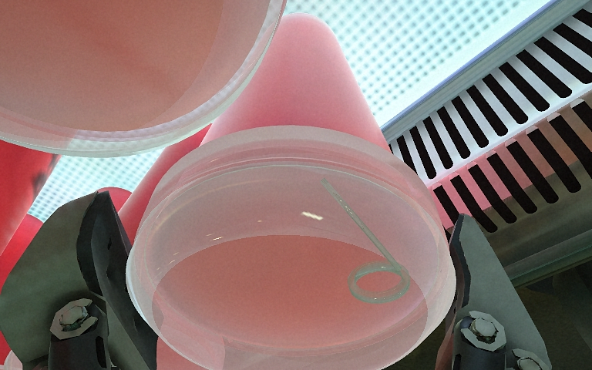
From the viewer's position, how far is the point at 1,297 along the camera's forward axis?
0.076 meters

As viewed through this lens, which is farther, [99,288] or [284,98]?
[284,98]

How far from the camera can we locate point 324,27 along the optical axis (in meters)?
0.218

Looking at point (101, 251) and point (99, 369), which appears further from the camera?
point (101, 251)

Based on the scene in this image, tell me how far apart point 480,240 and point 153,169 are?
0.667ft

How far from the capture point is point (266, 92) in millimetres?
125

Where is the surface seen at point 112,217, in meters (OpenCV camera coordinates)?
(-0.048, 0.009, 0.098)

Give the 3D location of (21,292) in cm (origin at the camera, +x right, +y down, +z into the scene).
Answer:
(-5.7, 2.2, 7.7)

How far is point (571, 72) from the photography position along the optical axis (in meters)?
0.211

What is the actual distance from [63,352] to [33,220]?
36.7 cm

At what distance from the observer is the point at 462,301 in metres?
0.091

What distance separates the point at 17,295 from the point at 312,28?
177mm

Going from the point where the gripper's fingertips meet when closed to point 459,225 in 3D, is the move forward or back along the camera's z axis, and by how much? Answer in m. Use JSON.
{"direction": "back", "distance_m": 0.022}

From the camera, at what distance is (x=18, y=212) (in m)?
0.165

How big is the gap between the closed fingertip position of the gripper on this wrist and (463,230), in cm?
5.5

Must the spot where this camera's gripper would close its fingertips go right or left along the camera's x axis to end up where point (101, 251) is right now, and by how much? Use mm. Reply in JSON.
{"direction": "left", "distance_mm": 47}

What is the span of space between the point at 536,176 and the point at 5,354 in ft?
1.018

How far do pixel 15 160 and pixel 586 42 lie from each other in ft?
0.993

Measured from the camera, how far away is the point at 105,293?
0.089 meters

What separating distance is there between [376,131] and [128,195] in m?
0.283

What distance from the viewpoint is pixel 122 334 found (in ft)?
0.292

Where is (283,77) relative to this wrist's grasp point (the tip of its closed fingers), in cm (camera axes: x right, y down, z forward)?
(-0.4, -4.6, 0.3)

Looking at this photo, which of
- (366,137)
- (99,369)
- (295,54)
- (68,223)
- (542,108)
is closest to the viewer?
(99,369)

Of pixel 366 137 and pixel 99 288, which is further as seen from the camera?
pixel 366 137

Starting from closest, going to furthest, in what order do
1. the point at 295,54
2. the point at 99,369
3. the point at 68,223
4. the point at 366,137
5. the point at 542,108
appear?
the point at 99,369
the point at 68,223
the point at 366,137
the point at 295,54
the point at 542,108

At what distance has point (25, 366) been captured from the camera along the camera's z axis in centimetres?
8.2

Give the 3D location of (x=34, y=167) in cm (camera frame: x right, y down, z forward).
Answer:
(-12.2, -0.8, 17.4)
